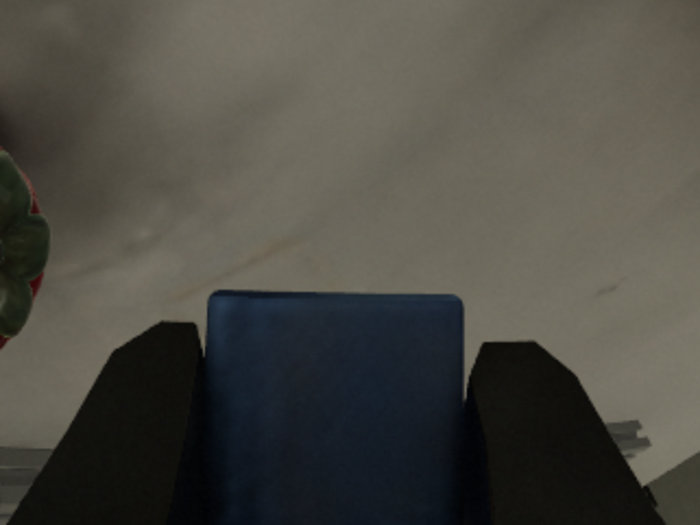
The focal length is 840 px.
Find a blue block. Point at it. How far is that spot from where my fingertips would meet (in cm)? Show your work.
Where the fingertips would meet: at (340, 402), depth ≈ 10.1 cm
Blue block: at (350, 475), depth ≈ 8.7 cm
Ahead = object depth - fingertip depth = 8.7 - 10.1 = -1.4 cm
Right of the fingertips ≈ 0.2 cm
Down from the fingertips ≈ 0.4 cm
Straight-line distance = √(ahead² + right² + down²) = √((-1.4)² + 0.2² + 0.4²) = 1.5 cm
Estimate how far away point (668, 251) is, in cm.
29.5
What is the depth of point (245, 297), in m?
0.09
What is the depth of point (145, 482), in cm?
7.4
